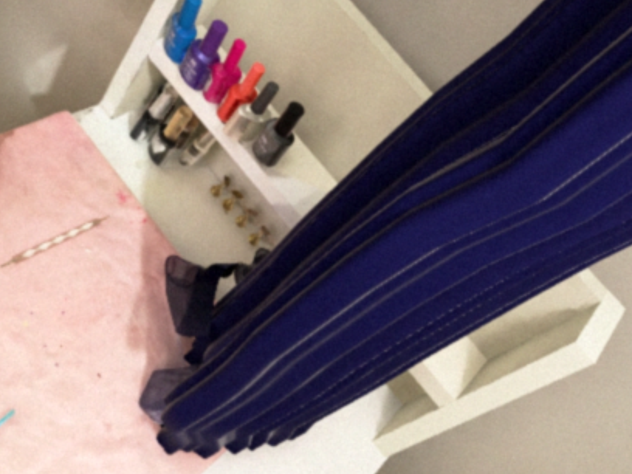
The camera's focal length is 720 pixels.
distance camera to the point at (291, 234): 54.7cm
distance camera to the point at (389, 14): 68.6cm
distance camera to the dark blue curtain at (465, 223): 35.0cm
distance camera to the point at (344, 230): 47.2cm
